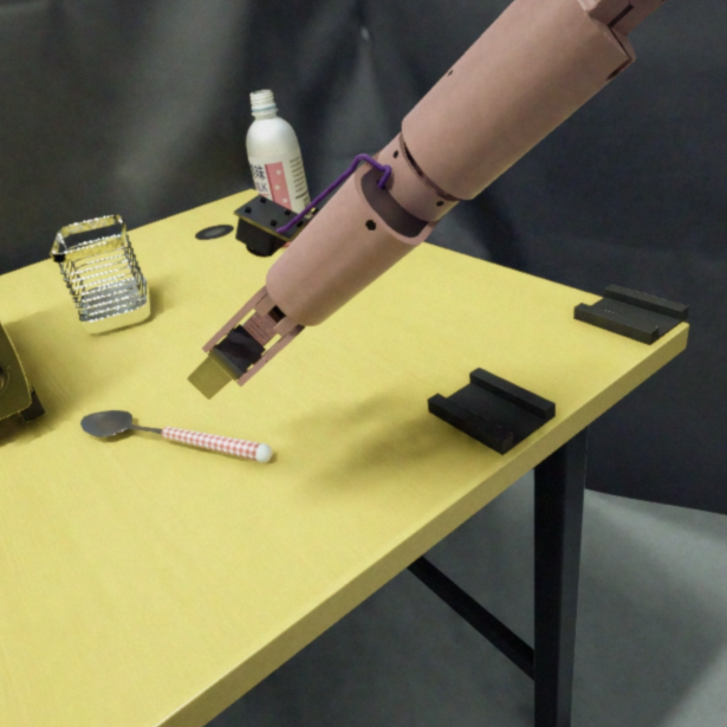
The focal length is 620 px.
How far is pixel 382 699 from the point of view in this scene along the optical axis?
1.05 m

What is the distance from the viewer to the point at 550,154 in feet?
3.35

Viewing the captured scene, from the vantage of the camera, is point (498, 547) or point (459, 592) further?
point (498, 547)

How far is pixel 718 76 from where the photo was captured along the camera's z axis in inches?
31.00

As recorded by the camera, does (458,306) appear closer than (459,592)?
Yes

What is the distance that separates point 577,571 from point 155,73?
0.93 m

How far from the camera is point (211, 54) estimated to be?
968 mm

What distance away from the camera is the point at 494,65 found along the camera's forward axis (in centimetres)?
23.4

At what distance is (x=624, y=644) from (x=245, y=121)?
43.59 inches

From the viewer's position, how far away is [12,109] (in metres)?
0.87

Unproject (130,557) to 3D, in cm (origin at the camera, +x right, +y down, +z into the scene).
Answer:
(-15.3, 12.7, 40.7)

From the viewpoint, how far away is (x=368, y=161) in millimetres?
279

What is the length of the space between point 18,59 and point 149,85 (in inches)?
7.06

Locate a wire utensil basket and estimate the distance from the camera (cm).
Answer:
[118, 297], 74.9 cm

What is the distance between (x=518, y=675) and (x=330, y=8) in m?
1.21

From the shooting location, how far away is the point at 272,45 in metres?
1.03

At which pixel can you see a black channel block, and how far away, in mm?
(614, 309), 572 mm

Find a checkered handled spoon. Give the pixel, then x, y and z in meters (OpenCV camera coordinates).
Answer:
(97, 427), at (-0.230, 0.055, 0.536)

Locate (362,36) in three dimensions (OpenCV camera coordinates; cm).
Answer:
(-0.2, -62.3, 116.9)

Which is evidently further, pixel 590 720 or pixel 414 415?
pixel 590 720
